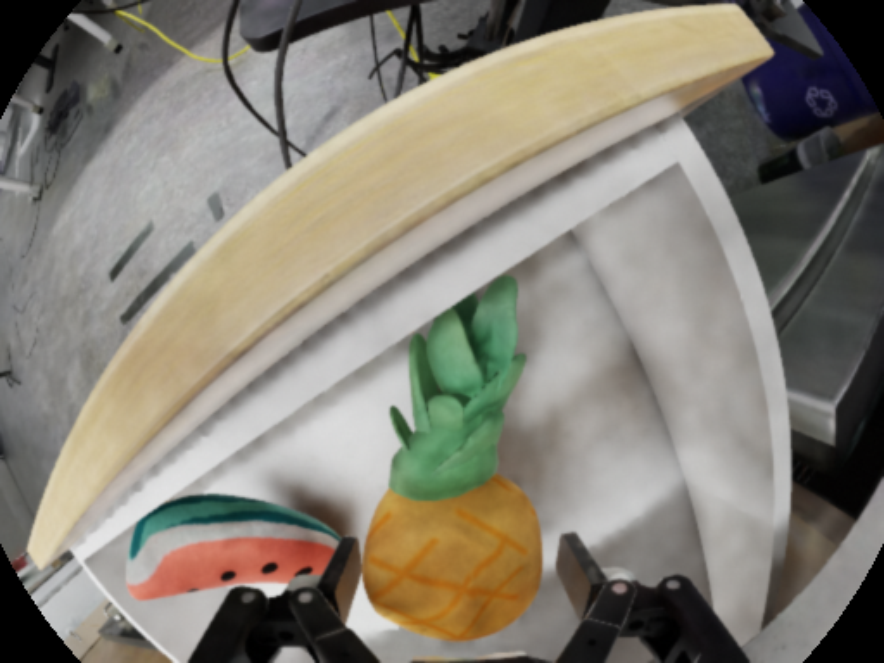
Do the fingers need to come up or go down in the wrist cam's view to aim at point (551, 278)? Format: JSON
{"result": "up"}
Tell me how the hand must move, in its own frame, to be at point (289, 482). (in millimetres) Format: JSON Positive means right and down and forward.
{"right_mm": -101, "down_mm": -3, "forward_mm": 44}
how should the end effector move to reach point (551, 304), relative to itself
(in millimetres) Format: JSON Count right and down and forward as positive.
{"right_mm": 49, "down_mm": -109, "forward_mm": 33}
How far must I push the gripper forward so the fingertips line up with point (551, 278) (millimetres)? Format: JSON
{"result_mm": 32}
Please say if point (551, 278) is on the left or right of the tool. Format: JSON
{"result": "right"}
